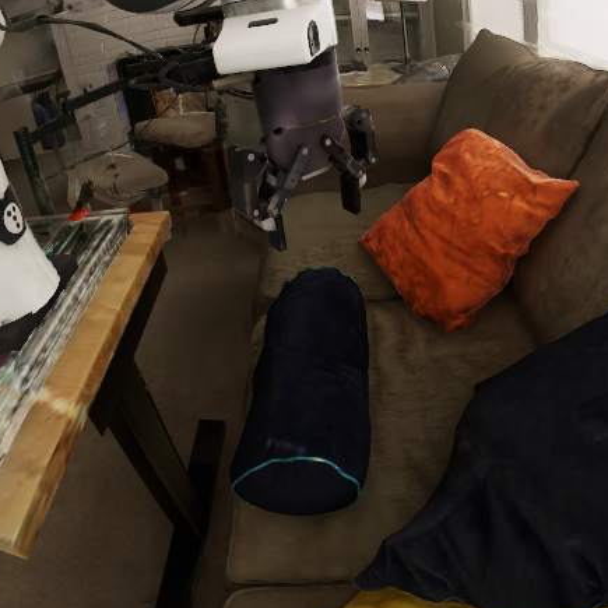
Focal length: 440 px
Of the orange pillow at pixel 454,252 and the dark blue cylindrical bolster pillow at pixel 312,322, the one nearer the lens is the dark blue cylindrical bolster pillow.
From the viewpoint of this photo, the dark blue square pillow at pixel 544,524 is 32.6 cm away.
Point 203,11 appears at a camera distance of 87.0 cm.
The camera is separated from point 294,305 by 71.3 cm.
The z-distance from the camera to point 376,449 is 66.9 cm.
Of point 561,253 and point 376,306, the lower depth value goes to point 561,253.
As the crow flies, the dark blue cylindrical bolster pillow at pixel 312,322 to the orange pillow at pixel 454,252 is 31.4 cm.
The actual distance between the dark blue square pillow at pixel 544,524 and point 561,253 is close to 52.4 cm.
